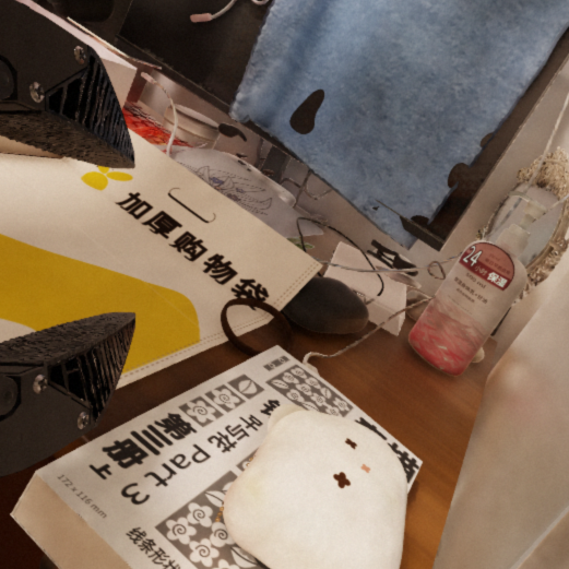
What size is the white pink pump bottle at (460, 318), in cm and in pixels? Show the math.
Physical span ≈ 14.1 cm
Endpoints: (430, 364), (509, 245)
Span in pixels = √((509 - 430)² + (364 - 245)²) = 143 px
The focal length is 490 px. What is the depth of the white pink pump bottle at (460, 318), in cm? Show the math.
Depth = focal length × physical span / span in pixels = 490 × 14.1 / 143 = 48.3 cm
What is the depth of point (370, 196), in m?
0.607
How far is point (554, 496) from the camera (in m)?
0.185
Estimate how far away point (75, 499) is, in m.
0.170
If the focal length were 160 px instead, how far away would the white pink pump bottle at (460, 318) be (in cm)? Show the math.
Depth = focal length × physical span / span in pixels = 160 × 14.1 / 143 = 15.8 cm
